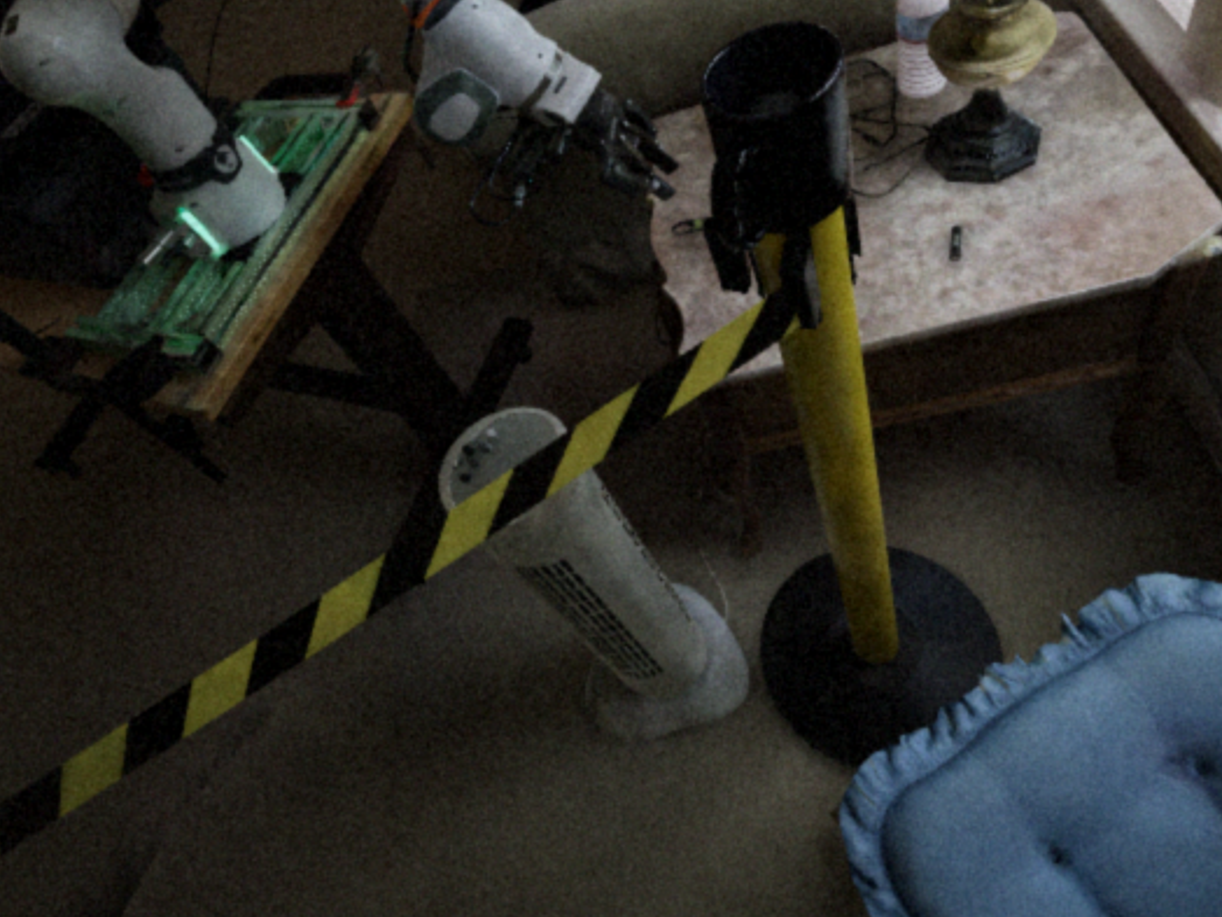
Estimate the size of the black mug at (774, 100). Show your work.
Real size ≈ 12.4 cm
Edge pixels: (767, 25), (787, 233)
Apparent size = √((787 − 767)² + (233 − 25)²) = 209 px
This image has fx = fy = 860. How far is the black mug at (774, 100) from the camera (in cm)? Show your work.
Depth = focal length × real size / apparent size = 860 × 12.4 / 209 = 51.0 cm
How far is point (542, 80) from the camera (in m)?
0.968
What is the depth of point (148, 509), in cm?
206.9
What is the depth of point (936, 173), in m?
1.136
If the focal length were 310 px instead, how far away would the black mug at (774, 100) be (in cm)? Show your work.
Depth = focal length × real size / apparent size = 310 × 12.4 / 209 = 18.4 cm
